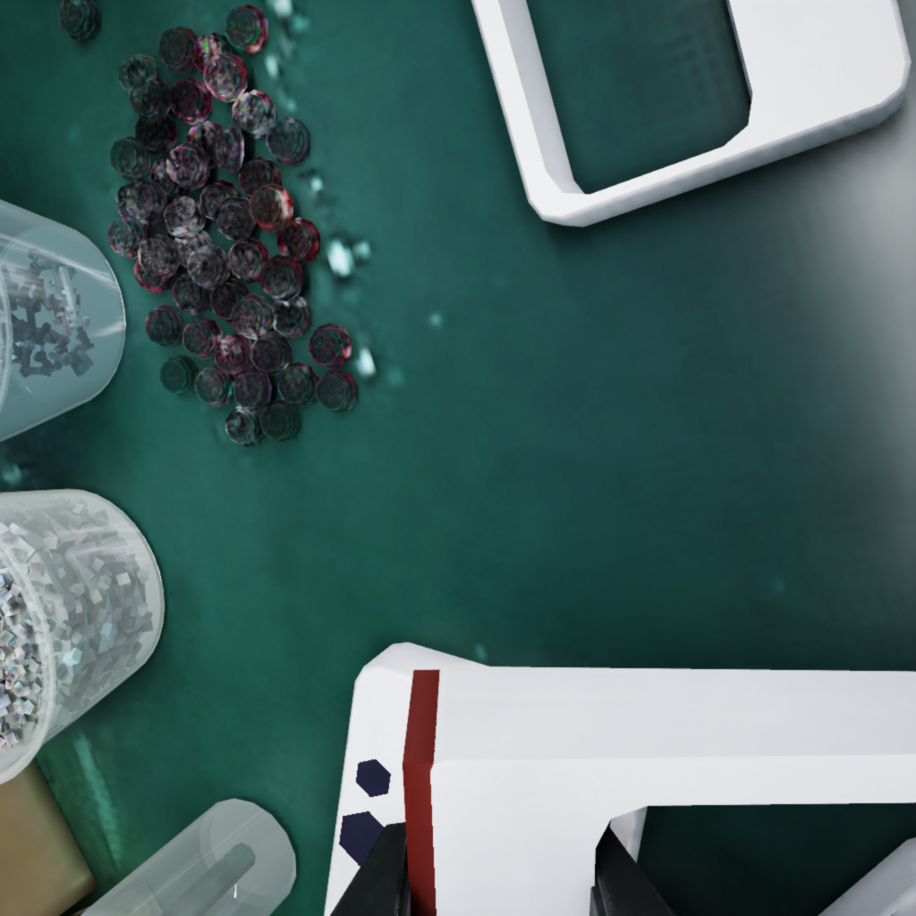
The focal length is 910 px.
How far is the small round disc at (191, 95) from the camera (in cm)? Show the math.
True size ≈ 1.0 cm
Edge pixels: (191, 78), (191, 125)
Size in the image = 125 - 78 = 47 px
Distance from the camera = focal length × true size / size in the image = 910 × 1.0 / 47 = 19.4 cm
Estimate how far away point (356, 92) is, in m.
0.197
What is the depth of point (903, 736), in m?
0.099
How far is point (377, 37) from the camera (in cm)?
19.3
